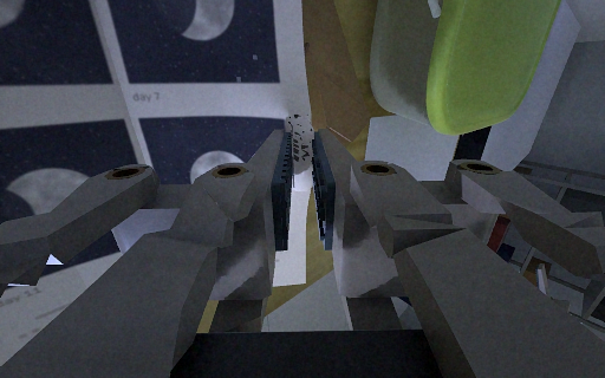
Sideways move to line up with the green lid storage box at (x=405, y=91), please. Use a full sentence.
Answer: In the left-right direction, the green lid storage box at (x=405, y=91) is displaced from the claw by 8.7cm right.
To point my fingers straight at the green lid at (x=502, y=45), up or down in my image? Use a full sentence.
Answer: Per the wrist feed, pointing the jaws at the green lid at (x=502, y=45) needs a move up.
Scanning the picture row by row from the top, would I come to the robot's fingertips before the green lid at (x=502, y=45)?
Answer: No.
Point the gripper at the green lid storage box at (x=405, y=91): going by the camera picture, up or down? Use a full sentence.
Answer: Pointing the TCP at the green lid storage box at (x=405, y=91) means moving it in the image up.
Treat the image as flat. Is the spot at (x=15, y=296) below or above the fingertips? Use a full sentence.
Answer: The spot at (x=15, y=296) appears below the fingertips in the image.
